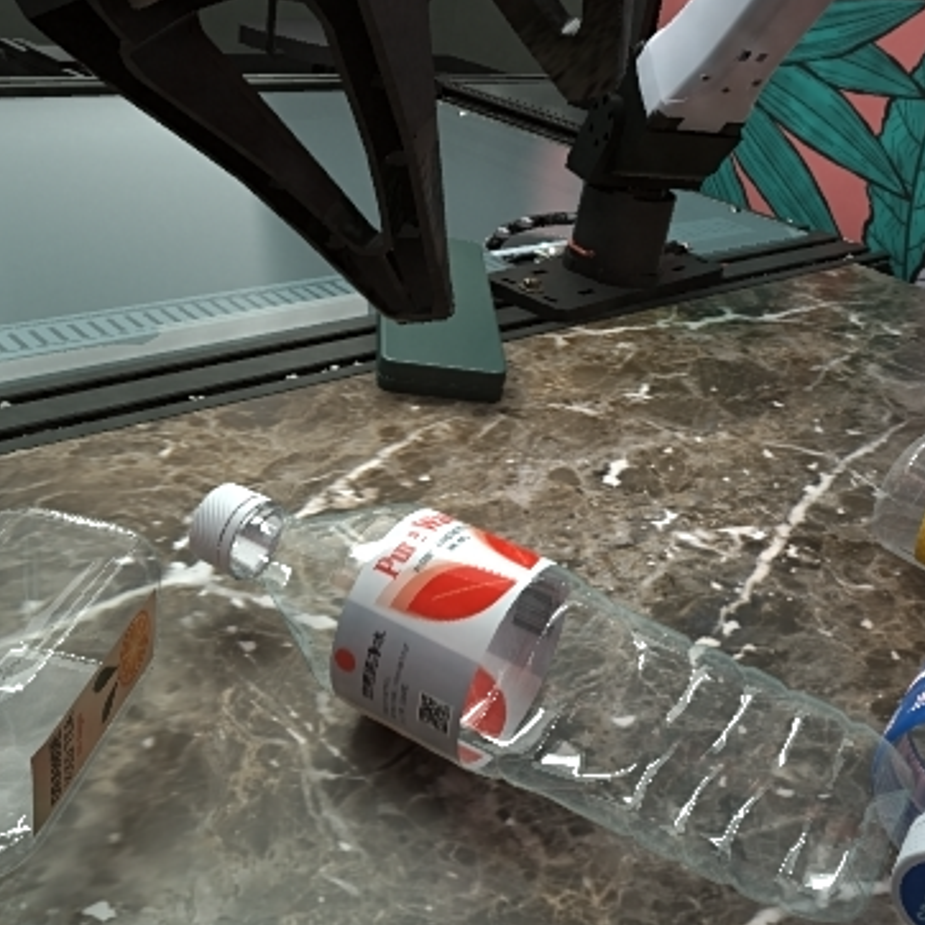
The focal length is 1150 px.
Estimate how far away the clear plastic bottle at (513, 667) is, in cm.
33.4
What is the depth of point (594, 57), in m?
0.251
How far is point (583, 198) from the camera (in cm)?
76.4
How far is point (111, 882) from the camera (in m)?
0.299
